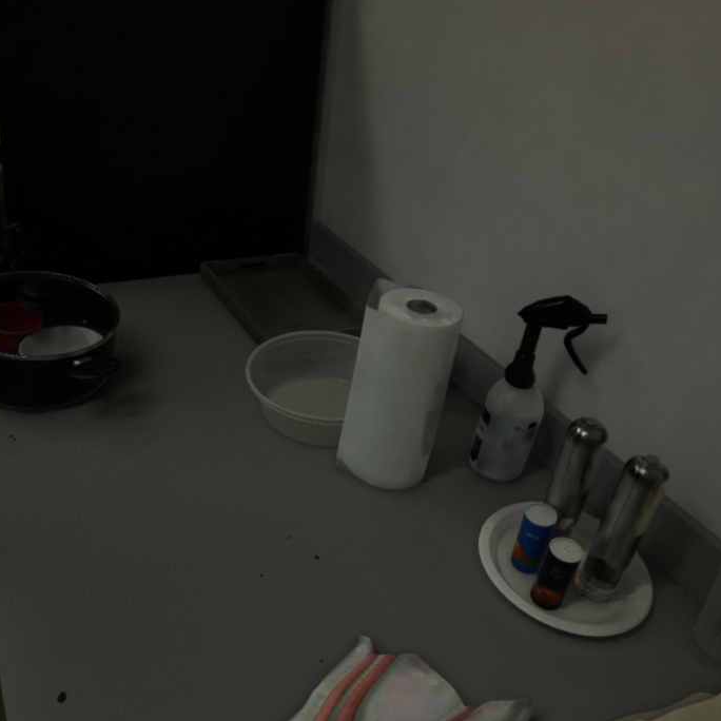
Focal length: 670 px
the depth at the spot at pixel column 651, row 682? 30.6 in
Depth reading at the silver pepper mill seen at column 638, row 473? 30.2 in
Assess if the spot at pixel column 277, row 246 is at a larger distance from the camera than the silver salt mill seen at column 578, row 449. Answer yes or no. yes
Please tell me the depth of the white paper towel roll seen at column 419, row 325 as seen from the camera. 34.0 in
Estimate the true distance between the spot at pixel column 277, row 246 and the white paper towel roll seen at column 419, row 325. 36.4 in
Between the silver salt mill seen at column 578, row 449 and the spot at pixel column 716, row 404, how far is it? 7.6 in
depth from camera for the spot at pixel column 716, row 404 33.4 in
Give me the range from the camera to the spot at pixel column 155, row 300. 55.5 in
